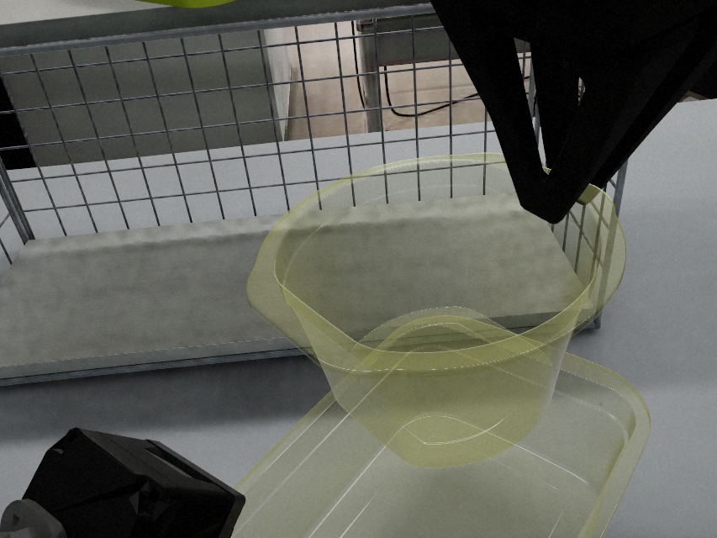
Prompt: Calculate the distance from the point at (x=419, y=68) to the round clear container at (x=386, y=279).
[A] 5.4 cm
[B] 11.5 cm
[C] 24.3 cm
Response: C

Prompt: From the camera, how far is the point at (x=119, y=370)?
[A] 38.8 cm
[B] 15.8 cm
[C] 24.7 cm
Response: A

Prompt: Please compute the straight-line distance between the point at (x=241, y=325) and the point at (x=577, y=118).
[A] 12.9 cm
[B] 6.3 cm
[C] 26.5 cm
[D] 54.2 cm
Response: C

